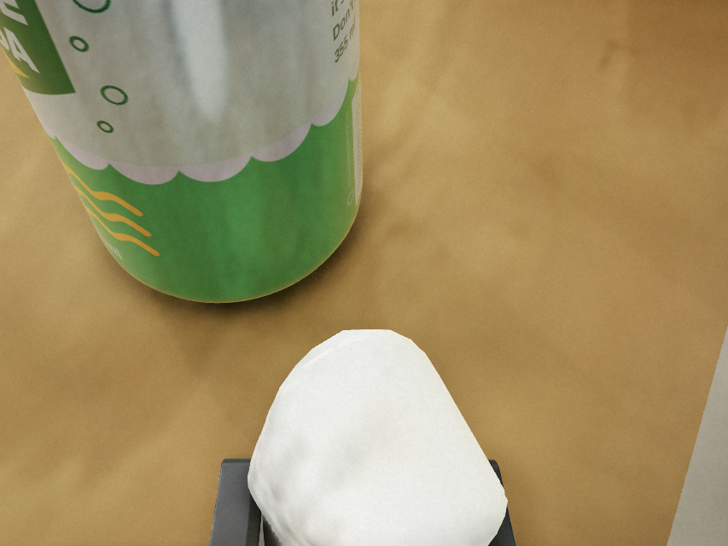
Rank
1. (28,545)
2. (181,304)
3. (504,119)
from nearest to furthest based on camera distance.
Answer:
(28,545), (181,304), (504,119)

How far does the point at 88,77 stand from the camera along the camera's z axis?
121 mm

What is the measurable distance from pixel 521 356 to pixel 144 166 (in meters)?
0.091

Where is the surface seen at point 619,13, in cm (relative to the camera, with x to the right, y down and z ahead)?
(7.4, -7.5, 23.3)

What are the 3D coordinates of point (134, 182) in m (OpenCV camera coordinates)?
(-0.041, -0.016, 0.142)

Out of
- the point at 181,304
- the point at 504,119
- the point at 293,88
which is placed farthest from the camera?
the point at 504,119

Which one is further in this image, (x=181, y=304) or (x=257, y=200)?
(x=181, y=304)

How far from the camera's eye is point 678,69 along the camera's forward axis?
219mm

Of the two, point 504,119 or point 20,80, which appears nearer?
point 20,80

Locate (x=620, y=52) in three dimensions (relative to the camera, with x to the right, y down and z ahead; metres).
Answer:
(0.072, -0.062, 0.225)

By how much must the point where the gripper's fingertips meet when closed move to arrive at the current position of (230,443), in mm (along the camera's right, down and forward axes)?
(-28, 0, 36)

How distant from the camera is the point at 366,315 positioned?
185 mm

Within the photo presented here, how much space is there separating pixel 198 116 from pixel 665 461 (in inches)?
4.43

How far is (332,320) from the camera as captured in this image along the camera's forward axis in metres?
0.184

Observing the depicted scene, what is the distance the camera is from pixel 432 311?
184 mm

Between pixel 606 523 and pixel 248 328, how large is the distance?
0.087 meters

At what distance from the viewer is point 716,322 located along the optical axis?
0.580ft

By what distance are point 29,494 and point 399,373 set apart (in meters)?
0.100

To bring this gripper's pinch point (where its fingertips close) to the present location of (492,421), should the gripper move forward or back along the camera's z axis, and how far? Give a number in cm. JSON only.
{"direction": "forward", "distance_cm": 3.5}

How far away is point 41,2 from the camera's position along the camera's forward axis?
10.9 centimetres

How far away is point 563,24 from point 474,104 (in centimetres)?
4.1

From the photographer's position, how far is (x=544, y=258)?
0.190 m

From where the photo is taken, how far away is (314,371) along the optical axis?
0.108m

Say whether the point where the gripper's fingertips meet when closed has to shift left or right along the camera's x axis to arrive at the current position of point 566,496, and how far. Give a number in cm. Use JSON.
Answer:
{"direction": "right", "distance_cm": 4.1}

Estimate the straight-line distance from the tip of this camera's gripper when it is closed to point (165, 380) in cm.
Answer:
6.3

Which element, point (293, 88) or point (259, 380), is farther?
point (259, 380)
